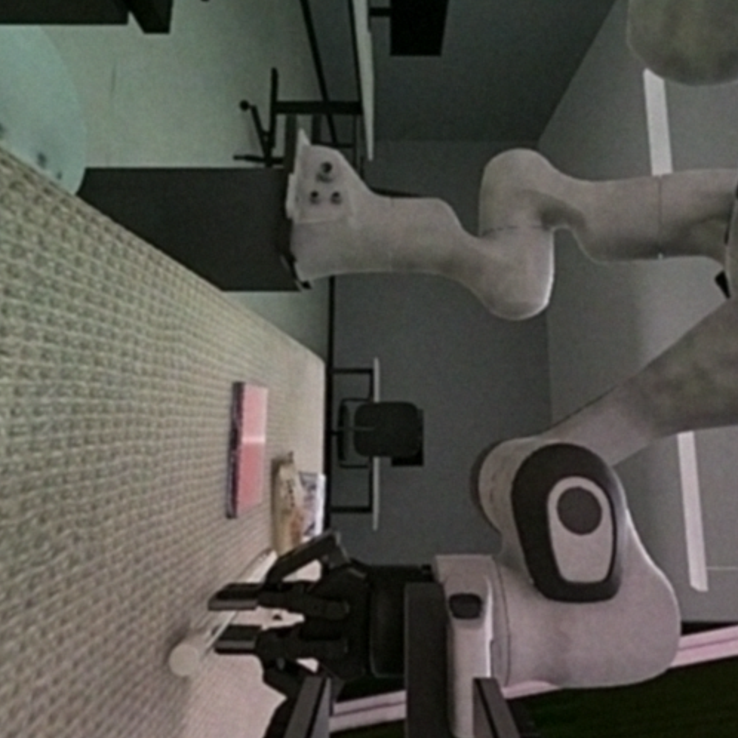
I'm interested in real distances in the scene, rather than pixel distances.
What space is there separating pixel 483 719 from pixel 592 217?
0.59 meters

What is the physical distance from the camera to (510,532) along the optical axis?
0.34m

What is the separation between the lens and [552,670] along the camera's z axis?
0.32 m

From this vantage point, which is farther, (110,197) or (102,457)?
(110,197)

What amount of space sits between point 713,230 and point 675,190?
66mm

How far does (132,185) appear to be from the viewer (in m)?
0.64

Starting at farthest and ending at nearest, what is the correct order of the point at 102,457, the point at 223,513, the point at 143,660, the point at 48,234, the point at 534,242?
the point at 534,242 → the point at 223,513 → the point at 143,660 → the point at 102,457 → the point at 48,234

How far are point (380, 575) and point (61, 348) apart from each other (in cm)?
26.4

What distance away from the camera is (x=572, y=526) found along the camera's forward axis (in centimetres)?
31.3

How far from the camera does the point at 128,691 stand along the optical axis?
0.904 feet

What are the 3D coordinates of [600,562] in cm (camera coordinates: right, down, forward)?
(16.3, 13.2, 30.8)

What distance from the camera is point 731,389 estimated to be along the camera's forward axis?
357 millimetres

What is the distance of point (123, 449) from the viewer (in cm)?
26.4

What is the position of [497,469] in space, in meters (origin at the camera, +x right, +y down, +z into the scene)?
(0.114, 0.084, 0.388)

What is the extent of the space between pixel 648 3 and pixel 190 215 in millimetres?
566

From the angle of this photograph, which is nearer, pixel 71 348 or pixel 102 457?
pixel 71 348

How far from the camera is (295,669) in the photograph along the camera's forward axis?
1.220 feet
